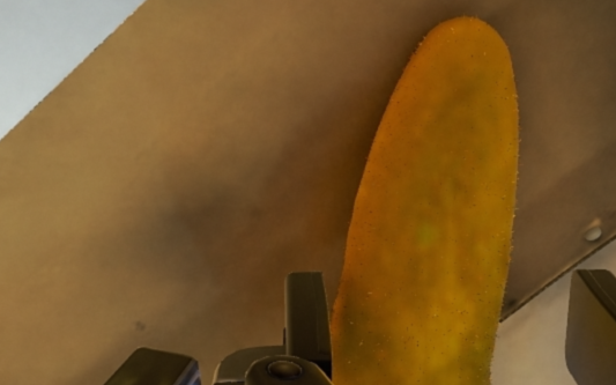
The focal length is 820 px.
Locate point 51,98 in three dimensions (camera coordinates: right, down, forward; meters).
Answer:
(-0.043, -0.016, 0.136)

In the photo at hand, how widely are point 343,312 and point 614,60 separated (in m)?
0.07

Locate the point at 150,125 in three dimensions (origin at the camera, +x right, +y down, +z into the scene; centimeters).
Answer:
(-2.8, -1.2, 14.5)

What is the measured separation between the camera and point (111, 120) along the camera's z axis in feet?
0.47

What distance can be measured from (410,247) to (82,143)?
6.1cm

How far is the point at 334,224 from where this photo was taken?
0.17 metres

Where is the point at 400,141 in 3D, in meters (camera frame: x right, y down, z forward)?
(0.016, -0.009, 0.144)

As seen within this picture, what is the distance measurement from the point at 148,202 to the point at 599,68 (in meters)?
0.09

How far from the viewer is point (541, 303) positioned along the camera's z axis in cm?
20.8

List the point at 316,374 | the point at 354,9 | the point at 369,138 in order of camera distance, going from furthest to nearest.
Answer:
the point at 369,138 > the point at 354,9 > the point at 316,374

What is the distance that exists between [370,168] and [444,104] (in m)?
0.02

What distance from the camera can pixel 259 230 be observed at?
168 millimetres

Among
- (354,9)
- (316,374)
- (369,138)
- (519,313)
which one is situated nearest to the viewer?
(316,374)

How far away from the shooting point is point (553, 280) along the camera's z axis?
0.21 meters

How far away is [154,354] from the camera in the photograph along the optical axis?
0.12 meters

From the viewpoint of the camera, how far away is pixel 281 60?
0.14 meters

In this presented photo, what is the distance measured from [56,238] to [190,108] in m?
0.04

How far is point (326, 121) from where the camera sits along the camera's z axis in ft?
0.51

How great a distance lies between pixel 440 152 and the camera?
0.462ft

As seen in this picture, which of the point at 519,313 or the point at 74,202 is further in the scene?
the point at 519,313

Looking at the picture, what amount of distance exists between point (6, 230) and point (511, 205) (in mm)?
93

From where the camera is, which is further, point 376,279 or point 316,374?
point 376,279
